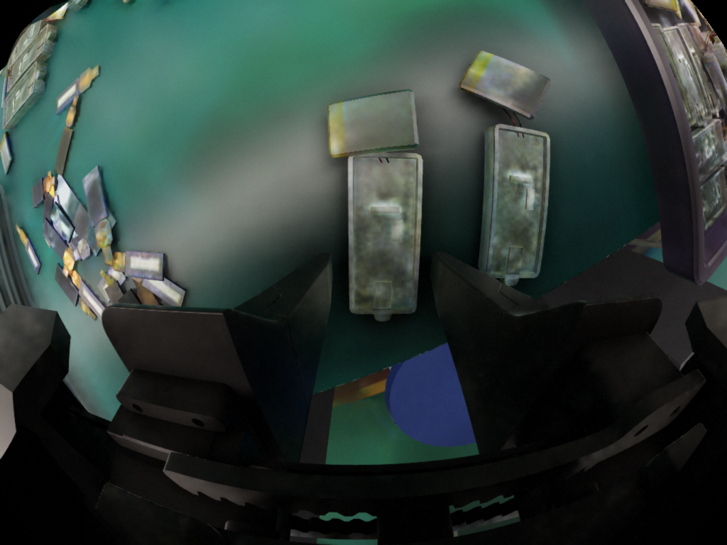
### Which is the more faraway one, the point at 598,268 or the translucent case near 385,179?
the point at 598,268

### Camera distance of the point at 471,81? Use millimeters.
86 mm

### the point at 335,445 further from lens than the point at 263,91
yes

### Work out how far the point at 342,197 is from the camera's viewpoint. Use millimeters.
108 mm

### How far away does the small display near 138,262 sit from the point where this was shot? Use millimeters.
111 mm

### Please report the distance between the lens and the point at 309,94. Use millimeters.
96 mm

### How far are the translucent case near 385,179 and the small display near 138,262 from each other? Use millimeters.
119 mm

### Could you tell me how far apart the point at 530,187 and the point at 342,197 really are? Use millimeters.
74 mm

